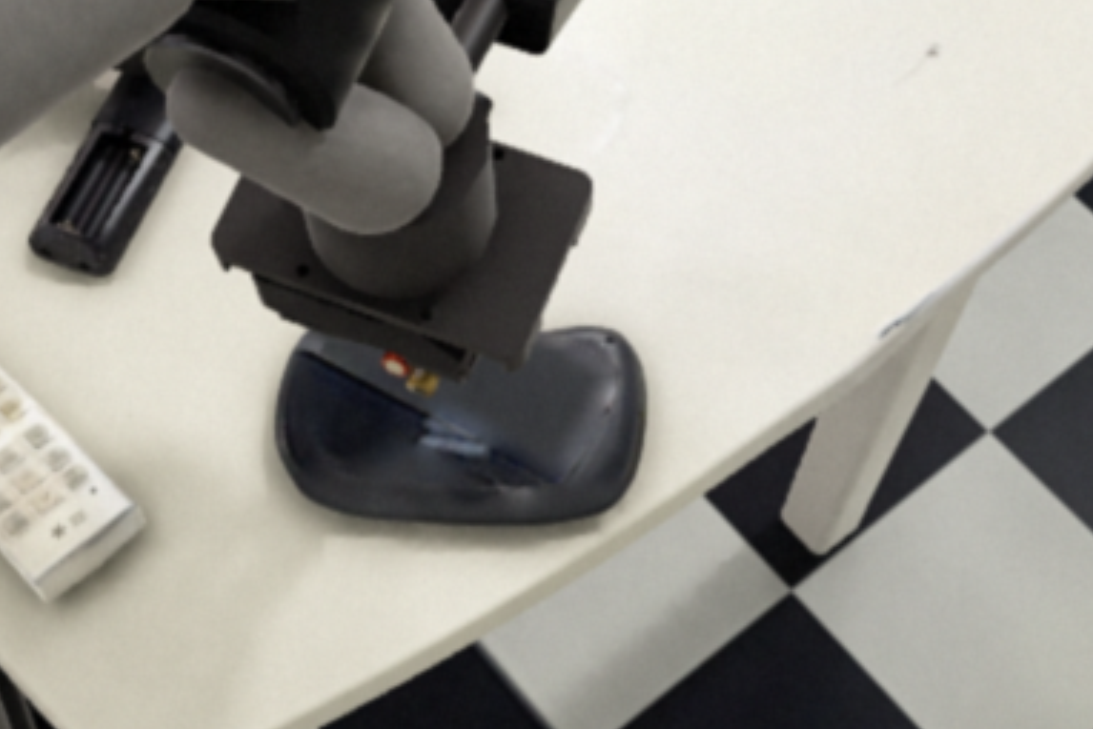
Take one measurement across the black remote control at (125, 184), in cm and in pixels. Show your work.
Real size ≈ 3.7 cm
Opposite edges: (74, 156), (154, 200)
Size in the image = √((154 − 74)² + (200 − 156)²) = 91 px
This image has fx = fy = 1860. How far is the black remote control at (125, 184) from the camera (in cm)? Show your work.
Distance from the camera = focal length × real size / size in the image = 1860 × 3.7 / 91 = 75.6 cm
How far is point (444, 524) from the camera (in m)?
0.680
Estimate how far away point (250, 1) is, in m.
0.444
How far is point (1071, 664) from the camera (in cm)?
142.5
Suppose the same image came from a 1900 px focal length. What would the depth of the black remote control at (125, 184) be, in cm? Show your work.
Distance from the camera = focal length × real size / size in the image = 1900 × 3.7 / 91 = 77.3 cm
